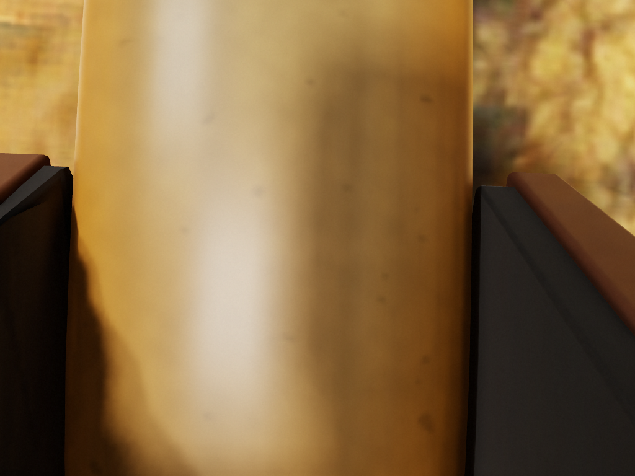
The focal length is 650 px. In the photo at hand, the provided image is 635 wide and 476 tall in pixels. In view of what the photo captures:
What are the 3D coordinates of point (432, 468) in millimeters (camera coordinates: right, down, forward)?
(9, 17, 48)

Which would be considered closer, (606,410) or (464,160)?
(606,410)

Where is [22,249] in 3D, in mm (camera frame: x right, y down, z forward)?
(-20, 1, 45)

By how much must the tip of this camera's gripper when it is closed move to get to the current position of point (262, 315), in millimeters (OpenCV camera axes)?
(0, -1, -14)

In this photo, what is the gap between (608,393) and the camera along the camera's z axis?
0.100ft

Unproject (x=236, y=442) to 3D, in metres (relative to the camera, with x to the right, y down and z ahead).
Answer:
(-0.006, 0.014, 0.046)

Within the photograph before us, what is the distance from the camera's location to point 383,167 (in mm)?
47

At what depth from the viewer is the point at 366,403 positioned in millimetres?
46

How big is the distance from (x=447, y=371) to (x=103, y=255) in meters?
0.027

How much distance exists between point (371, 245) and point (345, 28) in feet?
0.053

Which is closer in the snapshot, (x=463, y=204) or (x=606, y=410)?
(x=606, y=410)

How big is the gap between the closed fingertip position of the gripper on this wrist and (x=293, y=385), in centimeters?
1.5

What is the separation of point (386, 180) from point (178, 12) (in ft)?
0.065

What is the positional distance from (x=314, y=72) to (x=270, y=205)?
0.010 m

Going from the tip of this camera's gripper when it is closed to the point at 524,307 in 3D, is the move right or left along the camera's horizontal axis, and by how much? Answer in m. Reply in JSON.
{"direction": "right", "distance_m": 0.017}

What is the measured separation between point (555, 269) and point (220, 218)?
2.3cm

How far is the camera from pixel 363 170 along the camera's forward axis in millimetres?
47

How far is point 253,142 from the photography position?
46 millimetres

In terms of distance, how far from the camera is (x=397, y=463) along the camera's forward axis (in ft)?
0.155

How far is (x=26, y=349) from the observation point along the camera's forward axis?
0.151 ft

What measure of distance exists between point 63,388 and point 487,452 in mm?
35

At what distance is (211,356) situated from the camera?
0.046m

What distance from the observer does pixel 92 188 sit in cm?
4.9
